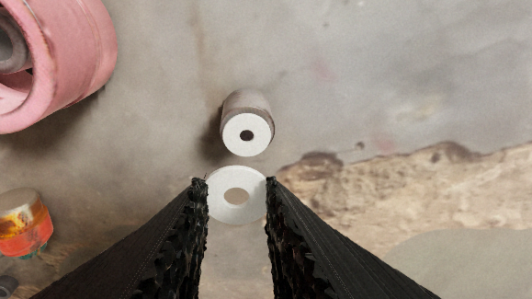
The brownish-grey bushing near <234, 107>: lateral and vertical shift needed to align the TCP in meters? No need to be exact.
Left 0.00 meters, up 0.02 meters
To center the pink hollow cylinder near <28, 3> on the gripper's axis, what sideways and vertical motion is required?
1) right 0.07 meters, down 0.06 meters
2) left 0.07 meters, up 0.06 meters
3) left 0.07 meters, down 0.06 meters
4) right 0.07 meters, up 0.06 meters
2
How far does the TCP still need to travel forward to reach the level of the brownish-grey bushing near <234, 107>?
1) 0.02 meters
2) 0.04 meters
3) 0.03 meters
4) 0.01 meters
2
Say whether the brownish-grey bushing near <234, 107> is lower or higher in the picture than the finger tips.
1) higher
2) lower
1
